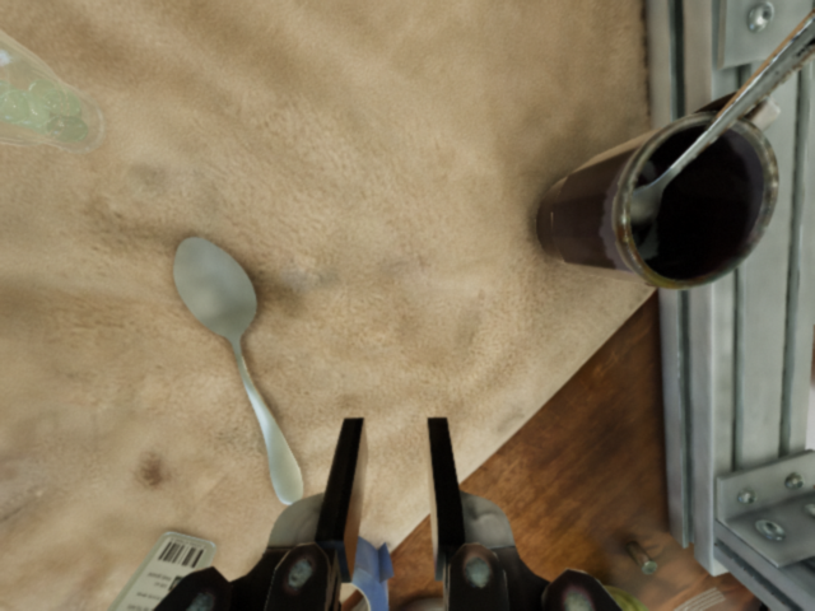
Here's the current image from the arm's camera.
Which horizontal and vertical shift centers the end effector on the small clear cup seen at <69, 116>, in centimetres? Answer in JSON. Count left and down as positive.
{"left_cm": 16.8, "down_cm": -10.3}
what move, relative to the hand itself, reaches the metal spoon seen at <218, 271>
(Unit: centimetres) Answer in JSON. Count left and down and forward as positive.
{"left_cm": 11.5, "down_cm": -1.9, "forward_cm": 10.8}
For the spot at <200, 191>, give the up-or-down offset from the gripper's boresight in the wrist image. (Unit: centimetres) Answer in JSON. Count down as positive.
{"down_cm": -6.4}
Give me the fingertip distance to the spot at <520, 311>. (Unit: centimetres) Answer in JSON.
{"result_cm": 15.5}
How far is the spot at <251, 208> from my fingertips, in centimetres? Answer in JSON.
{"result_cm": 16.8}
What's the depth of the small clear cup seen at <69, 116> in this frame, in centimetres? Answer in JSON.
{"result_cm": 15.8}
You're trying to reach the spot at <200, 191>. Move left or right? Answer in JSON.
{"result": "left"}
